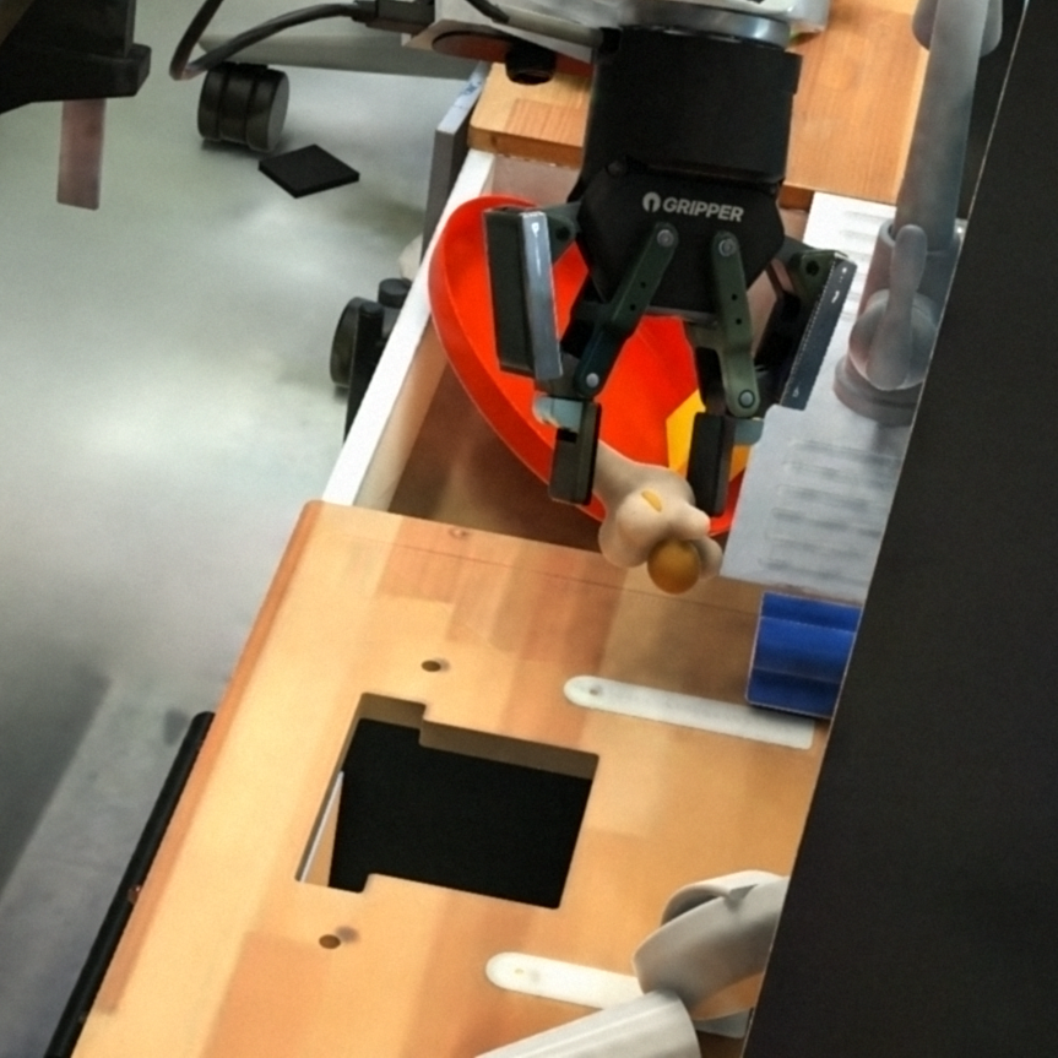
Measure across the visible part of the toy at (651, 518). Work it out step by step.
Physical span ≈ 4.0 cm
Edge pixels: (625, 567), (677, 473)
Span in the image = √((677 − 625)² + (567 − 473)²) = 107 px
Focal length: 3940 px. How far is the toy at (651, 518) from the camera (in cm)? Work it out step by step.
Distance from the camera = focal length × physical span ÷ span in the image = 3940 × 4.0 ÷ 107 = 147.3 cm
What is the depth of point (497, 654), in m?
1.45
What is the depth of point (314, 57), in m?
2.90
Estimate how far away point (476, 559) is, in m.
1.50
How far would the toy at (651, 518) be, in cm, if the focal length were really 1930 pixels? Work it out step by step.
Distance from the camera = focal length × physical span ÷ span in the image = 1930 × 4.0 ÷ 107 = 72.1 cm
